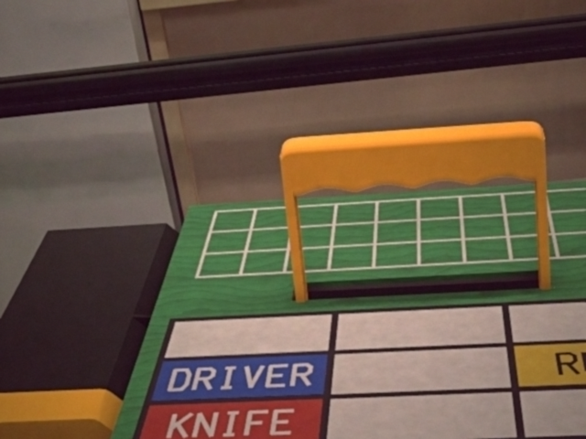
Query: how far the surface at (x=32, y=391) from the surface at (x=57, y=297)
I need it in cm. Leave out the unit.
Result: 7.1
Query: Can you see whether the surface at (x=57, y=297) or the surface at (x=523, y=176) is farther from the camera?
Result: surface at (x=57, y=297)
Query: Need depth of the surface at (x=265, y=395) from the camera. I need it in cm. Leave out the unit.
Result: 44.2
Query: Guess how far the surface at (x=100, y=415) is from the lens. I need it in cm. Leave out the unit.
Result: 45.4
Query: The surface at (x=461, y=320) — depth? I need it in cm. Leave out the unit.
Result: 46.9
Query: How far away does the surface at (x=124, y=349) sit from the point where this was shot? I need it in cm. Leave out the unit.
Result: 49.3
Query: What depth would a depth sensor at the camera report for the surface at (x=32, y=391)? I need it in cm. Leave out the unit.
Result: 47.3
